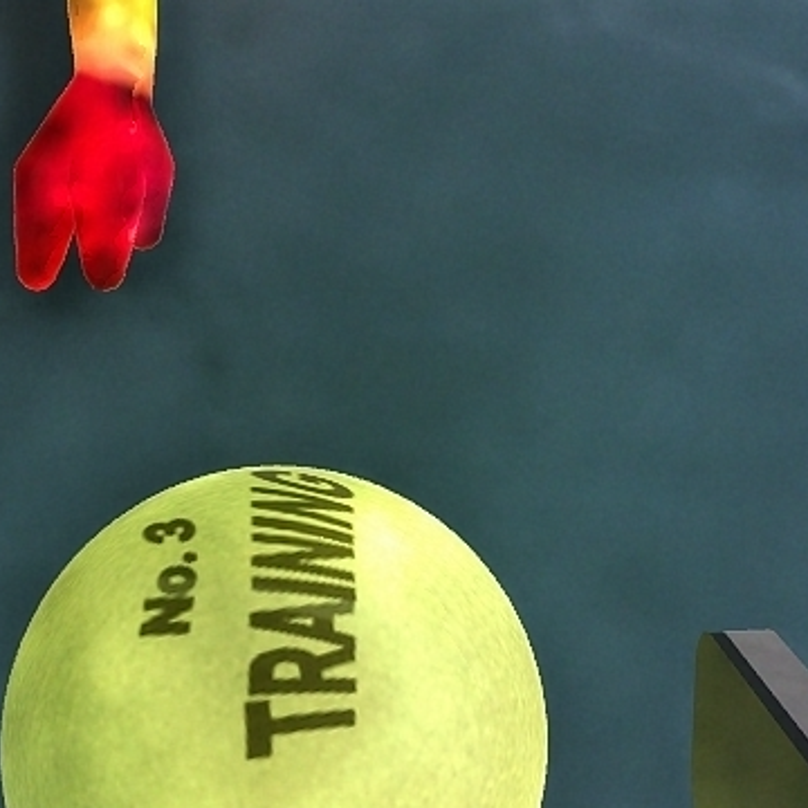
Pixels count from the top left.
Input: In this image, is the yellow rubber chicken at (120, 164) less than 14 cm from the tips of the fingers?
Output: Yes.
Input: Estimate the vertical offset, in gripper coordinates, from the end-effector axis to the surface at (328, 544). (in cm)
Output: It's 1.6 cm up in the gripper's frame.
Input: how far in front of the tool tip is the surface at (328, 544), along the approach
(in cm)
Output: Still 0.5 cm.
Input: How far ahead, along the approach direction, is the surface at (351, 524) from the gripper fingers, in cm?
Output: Approx. 0.9 cm.
